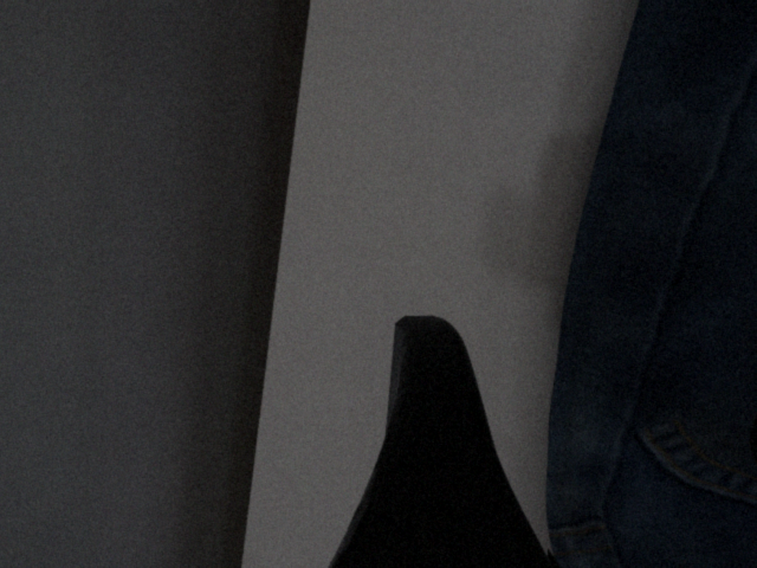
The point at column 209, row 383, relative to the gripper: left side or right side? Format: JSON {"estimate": "left"}
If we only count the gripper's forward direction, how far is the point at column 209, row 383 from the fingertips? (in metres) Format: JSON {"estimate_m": 0.188}
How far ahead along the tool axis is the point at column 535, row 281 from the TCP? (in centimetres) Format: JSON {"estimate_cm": 9.7}
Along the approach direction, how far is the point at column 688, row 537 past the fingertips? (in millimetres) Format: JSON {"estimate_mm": 51}
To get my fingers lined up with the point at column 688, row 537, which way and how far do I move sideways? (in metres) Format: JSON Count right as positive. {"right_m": 0.050}
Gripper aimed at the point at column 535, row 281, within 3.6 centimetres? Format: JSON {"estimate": false}
